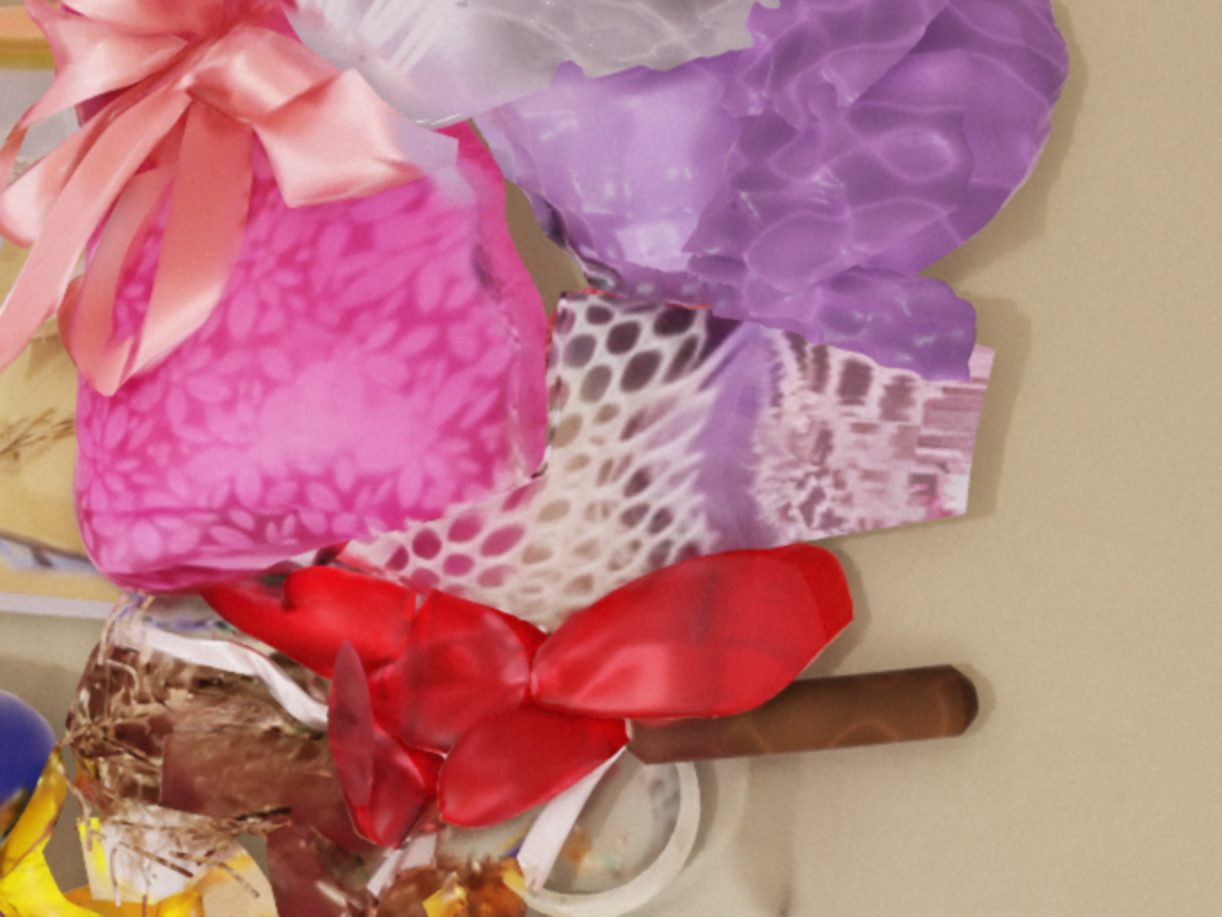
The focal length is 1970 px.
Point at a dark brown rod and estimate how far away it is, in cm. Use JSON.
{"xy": [933, 699], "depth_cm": 72.8}
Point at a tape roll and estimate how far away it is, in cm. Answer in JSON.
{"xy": [658, 880], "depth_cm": 73.4}
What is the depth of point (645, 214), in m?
0.78
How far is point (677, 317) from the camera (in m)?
0.80
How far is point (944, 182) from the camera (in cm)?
73.2
